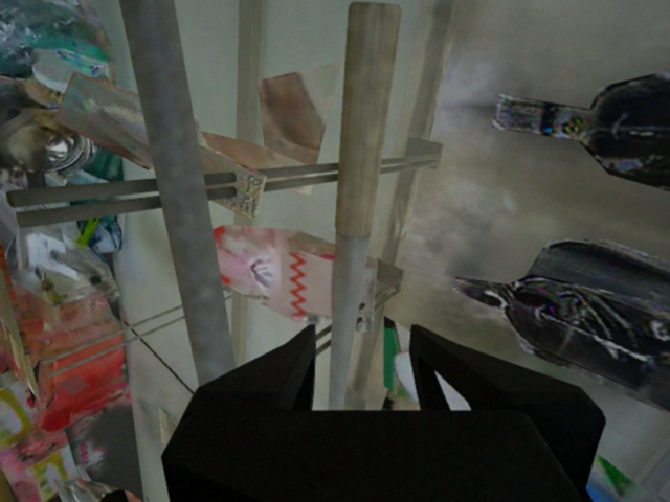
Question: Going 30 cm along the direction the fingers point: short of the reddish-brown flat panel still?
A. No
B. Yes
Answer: A.

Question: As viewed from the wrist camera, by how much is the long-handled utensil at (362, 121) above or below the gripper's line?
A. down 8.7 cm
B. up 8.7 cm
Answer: B.

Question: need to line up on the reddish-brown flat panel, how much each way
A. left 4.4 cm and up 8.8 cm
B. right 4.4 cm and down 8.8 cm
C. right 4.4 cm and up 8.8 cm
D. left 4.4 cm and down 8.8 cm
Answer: A.

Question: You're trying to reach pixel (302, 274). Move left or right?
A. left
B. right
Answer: A.

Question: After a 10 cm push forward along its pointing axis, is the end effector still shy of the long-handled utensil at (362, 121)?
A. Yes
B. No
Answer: B.

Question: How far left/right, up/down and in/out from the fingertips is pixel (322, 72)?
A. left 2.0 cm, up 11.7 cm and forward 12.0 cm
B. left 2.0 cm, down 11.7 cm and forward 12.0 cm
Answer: A.

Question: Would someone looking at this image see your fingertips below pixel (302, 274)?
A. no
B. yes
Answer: B.

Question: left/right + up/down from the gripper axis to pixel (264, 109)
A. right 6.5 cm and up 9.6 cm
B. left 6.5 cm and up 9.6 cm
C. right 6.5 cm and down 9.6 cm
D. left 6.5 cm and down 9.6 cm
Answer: B.

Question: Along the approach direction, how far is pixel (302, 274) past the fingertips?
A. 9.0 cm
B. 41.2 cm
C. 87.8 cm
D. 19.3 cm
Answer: D.

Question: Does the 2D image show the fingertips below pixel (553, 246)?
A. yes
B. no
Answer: A.

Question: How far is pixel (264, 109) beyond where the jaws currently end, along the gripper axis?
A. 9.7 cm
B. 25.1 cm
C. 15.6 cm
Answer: C.

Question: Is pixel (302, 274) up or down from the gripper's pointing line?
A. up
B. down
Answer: B.

